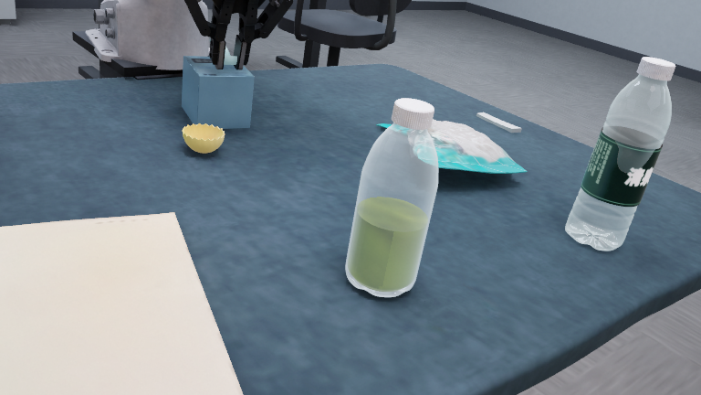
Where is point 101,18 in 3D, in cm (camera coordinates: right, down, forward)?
(-38.2, -27.4, 97.5)

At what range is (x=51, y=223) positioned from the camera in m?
0.530

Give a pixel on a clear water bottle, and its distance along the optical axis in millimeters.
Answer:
[622, 145], 604 millimeters

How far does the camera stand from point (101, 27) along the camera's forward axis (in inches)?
40.55

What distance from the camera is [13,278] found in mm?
455

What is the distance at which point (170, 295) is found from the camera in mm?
459

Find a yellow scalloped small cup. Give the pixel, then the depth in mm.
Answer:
(198,137), 738 mm

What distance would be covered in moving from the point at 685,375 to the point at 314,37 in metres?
1.858

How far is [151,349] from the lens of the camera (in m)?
0.407

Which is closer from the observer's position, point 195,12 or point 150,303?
point 150,303

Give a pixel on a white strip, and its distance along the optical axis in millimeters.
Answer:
(490, 118), 999 millimeters

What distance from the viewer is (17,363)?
38.3cm

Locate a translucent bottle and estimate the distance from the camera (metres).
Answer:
[382, 216], 0.484 metres

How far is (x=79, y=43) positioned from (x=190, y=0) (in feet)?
1.377

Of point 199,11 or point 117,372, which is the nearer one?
point 117,372

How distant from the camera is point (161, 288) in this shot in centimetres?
46.5

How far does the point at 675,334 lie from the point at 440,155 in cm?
151.3

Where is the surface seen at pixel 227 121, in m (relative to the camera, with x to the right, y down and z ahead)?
(-0.154, -0.095, 0.796)

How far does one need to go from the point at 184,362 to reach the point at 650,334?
1.796 m

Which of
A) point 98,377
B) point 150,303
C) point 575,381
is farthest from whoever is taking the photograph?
point 575,381

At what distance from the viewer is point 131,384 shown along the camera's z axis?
37.9 cm
